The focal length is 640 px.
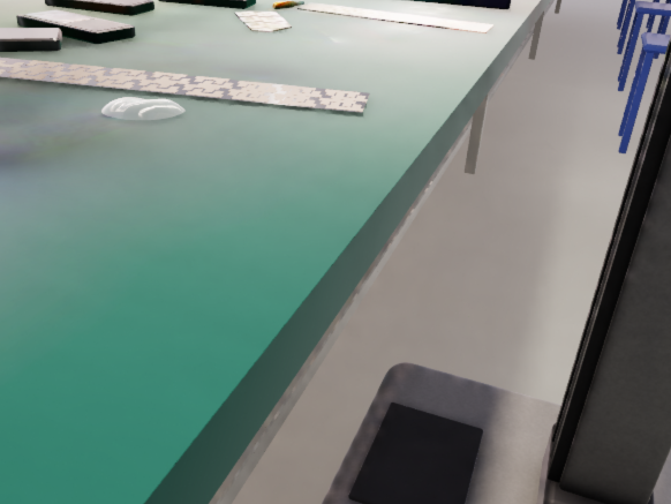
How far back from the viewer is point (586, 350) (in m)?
0.701

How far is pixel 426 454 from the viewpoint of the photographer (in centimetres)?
92.9

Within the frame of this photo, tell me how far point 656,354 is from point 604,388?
0.070 metres

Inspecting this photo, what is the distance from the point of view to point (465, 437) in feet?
3.158

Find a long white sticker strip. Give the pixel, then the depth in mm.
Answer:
(311, 7), 888 mm

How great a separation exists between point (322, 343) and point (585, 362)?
0.534 m

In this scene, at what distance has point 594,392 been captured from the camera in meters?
0.710

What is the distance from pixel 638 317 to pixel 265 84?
17.22 inches

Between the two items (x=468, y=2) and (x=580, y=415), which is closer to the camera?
(x=580, y=415)

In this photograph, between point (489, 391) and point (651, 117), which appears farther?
point (489, 391)

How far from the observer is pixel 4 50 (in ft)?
1.927

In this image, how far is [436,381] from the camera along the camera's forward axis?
1.081 meters

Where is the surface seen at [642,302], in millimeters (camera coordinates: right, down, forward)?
(310, 51, 643)

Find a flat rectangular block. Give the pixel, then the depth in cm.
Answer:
[76,24], 65.5 cm

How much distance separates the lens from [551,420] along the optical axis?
1.013 metres

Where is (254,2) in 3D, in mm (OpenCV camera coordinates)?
(-112, -345, 888)

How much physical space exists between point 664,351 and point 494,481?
0.349 meters

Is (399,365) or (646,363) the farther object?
(399,365)

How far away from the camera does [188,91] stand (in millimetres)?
504
